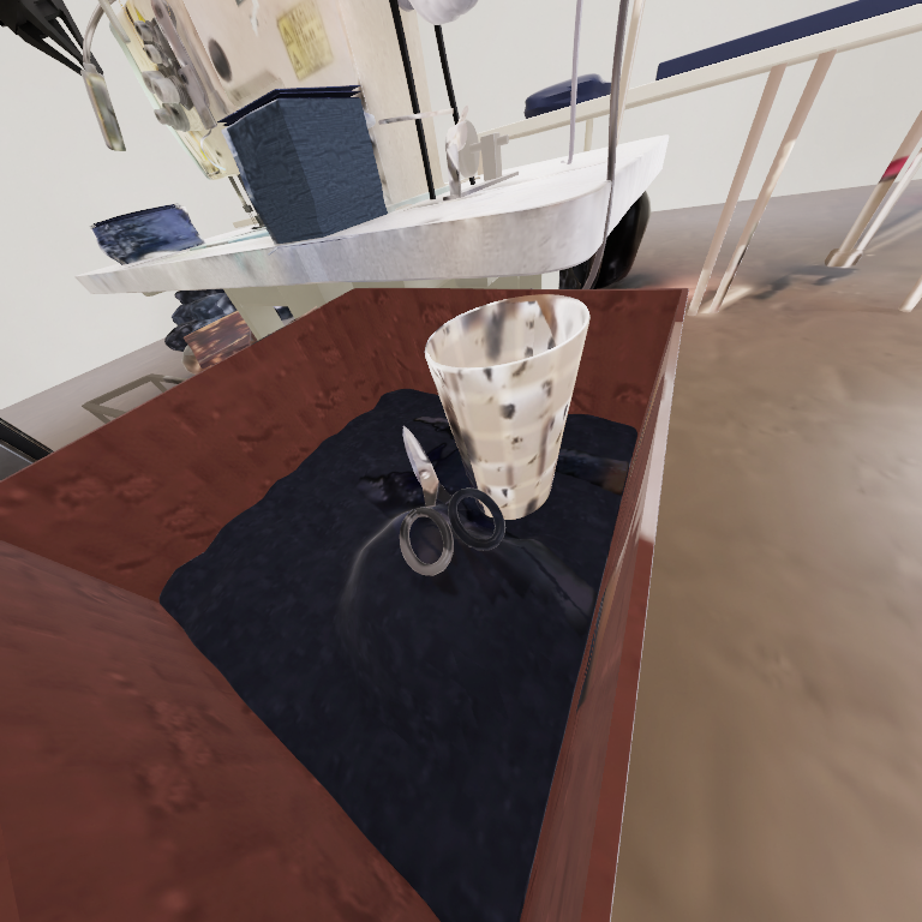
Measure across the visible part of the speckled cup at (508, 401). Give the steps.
Physical span ~ 8.4 cm
Edge pixels: (435, 384), (567, 415)
Apparent span = sqrt((567 - 435)**2 + (415 - 384)**2) = 136 px
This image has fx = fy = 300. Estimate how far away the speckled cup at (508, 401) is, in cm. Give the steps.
Depth = focal length * physical span / apparent span = 300 * 8.4 / 136 = 18.5 cm
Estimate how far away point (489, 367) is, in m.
0.14
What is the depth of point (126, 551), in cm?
25.2
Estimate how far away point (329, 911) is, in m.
0.11
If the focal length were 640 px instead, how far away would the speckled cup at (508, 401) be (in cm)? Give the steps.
Depth = focal length * physical span / apparent span = 640 * 8.4 / 136 = 39.5 cm
